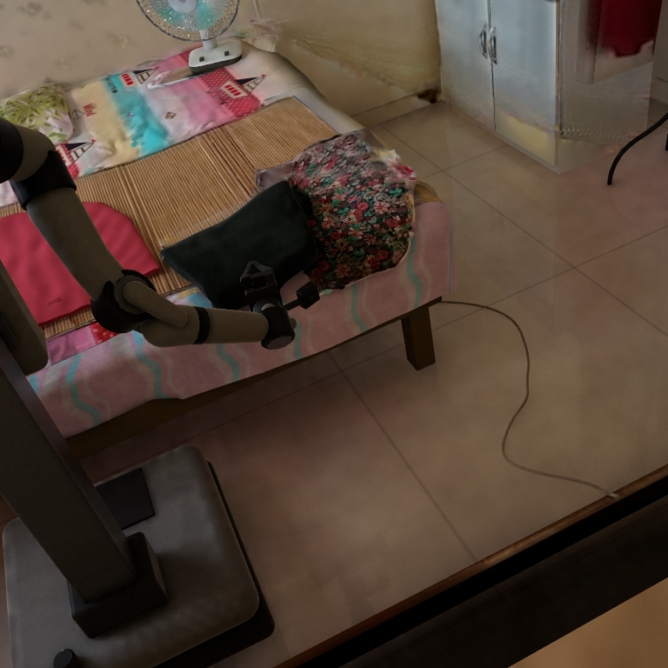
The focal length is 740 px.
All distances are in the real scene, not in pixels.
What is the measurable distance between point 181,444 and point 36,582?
0.581 metres

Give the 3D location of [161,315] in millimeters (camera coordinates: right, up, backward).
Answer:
(-269, 29, -1148)

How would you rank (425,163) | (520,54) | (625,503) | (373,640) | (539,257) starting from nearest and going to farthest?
(373,640)
(625,503)
(539,257)
(520,54)
(425,163)

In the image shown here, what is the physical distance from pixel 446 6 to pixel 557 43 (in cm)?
68.8

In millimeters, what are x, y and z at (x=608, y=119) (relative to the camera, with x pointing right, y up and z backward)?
(981, 766, -2637)

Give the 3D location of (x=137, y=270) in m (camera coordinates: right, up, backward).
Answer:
(-0.449, 0.146, -1.689)

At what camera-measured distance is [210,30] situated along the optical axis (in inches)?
102.34

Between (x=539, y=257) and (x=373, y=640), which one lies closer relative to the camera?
(x=373, y=640)

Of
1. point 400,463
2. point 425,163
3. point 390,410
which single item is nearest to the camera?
point 400,463

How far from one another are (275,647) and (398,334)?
97.9cm

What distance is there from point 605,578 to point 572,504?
0.189 meters

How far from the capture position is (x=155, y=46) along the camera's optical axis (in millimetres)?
2744

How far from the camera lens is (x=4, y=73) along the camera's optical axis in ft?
8.517

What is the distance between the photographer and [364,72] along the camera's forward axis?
123.30 inches

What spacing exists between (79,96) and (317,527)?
5.892ft

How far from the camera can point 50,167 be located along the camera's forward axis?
3.625 ft

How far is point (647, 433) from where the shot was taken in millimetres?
1755

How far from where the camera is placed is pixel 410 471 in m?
1.797

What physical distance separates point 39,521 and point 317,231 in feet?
2.700

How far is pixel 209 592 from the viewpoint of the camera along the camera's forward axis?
1.409 m

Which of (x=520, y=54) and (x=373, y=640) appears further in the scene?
(x=520, y=54)

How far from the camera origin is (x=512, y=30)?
8.398 ft

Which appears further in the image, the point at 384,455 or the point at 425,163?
the point at 425,163
